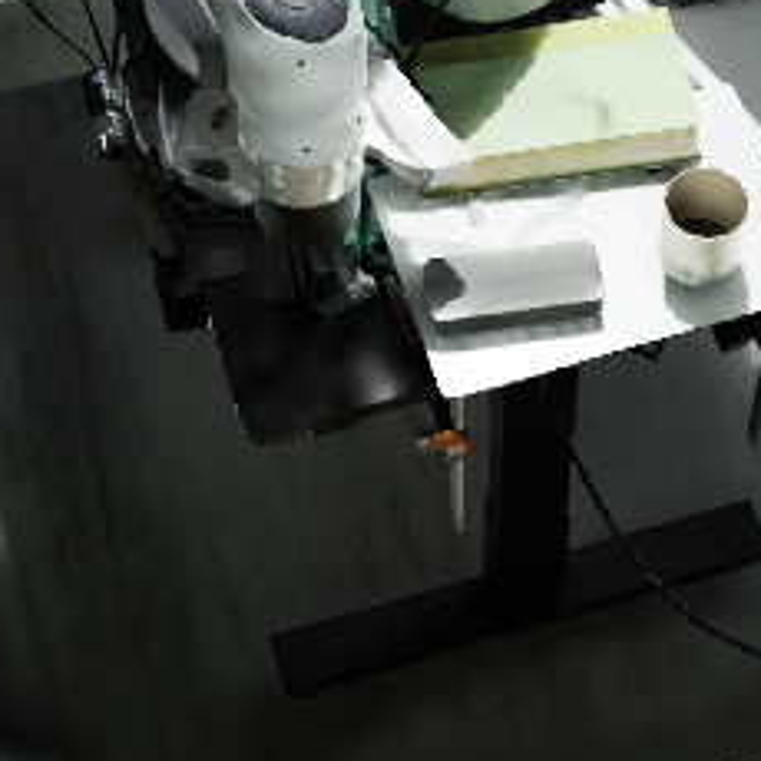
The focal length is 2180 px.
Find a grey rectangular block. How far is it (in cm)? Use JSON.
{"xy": [527, 299], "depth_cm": 158.3}
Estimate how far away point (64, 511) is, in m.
2.65
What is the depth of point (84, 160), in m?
2.93
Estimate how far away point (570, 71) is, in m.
1.69
